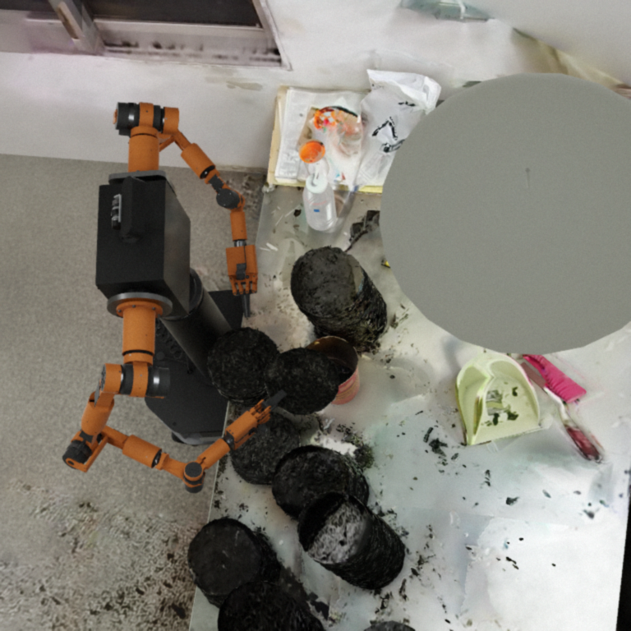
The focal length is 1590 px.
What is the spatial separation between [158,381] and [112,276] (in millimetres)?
292

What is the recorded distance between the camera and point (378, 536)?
4.202 metres

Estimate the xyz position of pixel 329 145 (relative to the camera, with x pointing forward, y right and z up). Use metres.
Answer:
(4.927, 0.044, 0.527)

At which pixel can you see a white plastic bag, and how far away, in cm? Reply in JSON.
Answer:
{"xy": [386, 126], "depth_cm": 487.6}

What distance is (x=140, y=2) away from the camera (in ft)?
15.884

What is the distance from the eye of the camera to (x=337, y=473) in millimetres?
4304

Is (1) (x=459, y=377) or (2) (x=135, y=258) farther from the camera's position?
(1) (x=459, y=377)

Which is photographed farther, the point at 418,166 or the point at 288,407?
the point at 288,407

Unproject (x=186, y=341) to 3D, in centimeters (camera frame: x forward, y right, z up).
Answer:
(463.9, -37.7, -7.5)

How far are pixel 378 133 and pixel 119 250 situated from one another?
3.756ft

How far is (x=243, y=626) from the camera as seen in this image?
4.163 m

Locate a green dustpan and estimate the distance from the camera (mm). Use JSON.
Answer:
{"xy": [510, 399], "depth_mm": 4564}

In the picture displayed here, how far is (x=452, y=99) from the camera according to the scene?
8.372 feet

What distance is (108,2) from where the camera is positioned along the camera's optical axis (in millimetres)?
4873

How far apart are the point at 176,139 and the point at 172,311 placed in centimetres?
64.7

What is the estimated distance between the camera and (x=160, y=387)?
400.9cm

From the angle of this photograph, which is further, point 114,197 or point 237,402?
point 237,402

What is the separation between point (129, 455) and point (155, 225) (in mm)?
661

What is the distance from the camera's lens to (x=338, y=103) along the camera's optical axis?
4969mm
